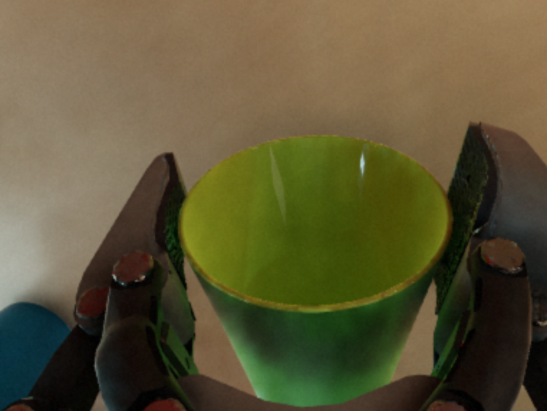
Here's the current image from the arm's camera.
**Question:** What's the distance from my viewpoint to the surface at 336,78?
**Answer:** ~6.7 inches.

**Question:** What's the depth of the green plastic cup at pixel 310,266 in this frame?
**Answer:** ~6.8 inches.

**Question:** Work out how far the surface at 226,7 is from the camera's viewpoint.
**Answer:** ~6.7 inches.

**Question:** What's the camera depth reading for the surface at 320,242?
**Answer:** ~6.5 inches.

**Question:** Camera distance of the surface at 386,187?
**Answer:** ~5.5 inches.

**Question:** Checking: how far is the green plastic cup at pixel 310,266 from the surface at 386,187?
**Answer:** ~2.0 inches.

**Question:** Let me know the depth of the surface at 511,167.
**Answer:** ~3.2 inches.

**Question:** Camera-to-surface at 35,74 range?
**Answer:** ~8.1 inches.

